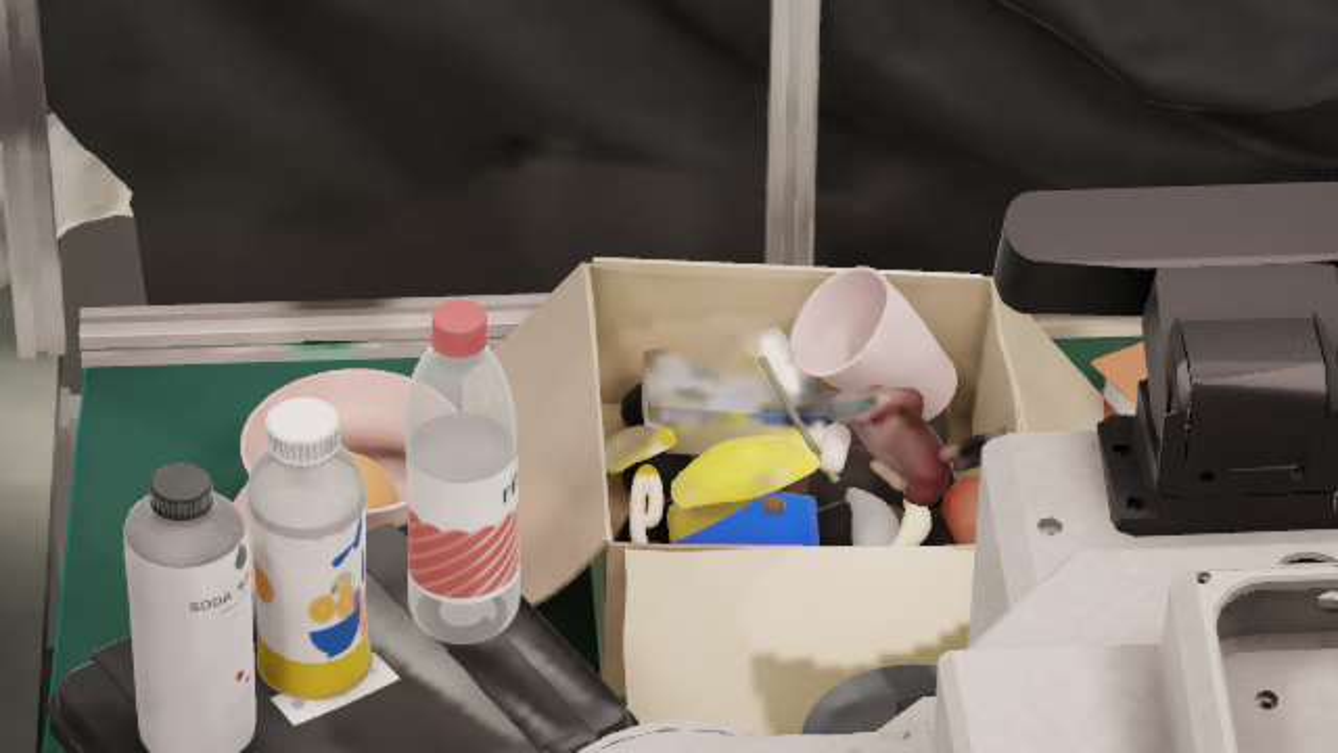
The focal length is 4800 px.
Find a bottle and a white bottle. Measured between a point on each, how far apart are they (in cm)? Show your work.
Bottle: pixel (293, 639), depth ≈ 265.7 cm
White bottle: pixel (199, 628), depth ≈ 256.7 cm
Gap across the image ≈ 4.5 cm
Depth gap = 265.7 − 256.7 = 9.0 cm
Total distance = √(gap across the image² + depth gap²) = √(4.5² + 9.0²) = 10.1 cm
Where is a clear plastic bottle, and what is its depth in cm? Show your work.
Location: (473, 394)
Opposite edges: (407, 472), (518, 470)
Size in the image = √((518 − 407)² + (472 − 470)²) = 111 px
Real size ≈ 6.1 cm
Distance = focal length × real size / size in the image = 4800 × 6.1 / 111 = 263.8 cm
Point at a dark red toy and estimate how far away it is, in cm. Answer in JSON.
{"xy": [885, 429], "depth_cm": 292.4}
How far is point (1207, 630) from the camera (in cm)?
158.8
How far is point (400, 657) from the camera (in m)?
2.711
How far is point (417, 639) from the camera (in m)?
2.721
